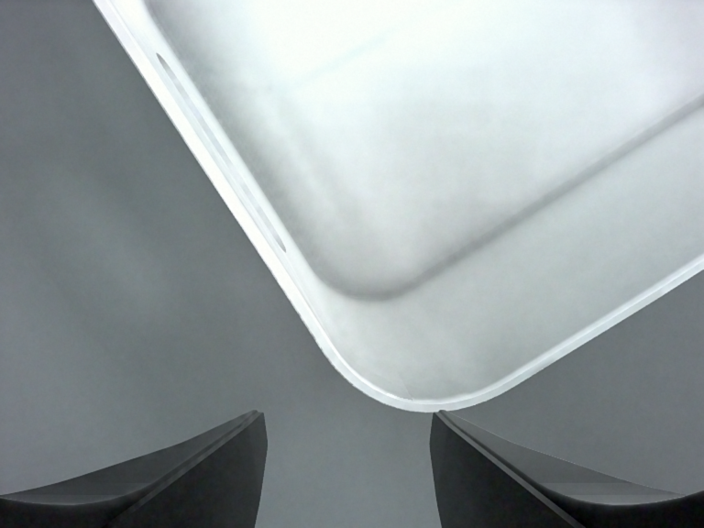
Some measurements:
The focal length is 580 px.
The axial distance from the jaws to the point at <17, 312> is 97 millimetres.
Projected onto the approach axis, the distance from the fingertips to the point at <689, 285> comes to 145 millimetres.
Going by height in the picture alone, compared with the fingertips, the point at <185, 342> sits higher.
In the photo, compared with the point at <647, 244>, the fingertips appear lower.
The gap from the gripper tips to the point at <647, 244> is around 132 millimetres.
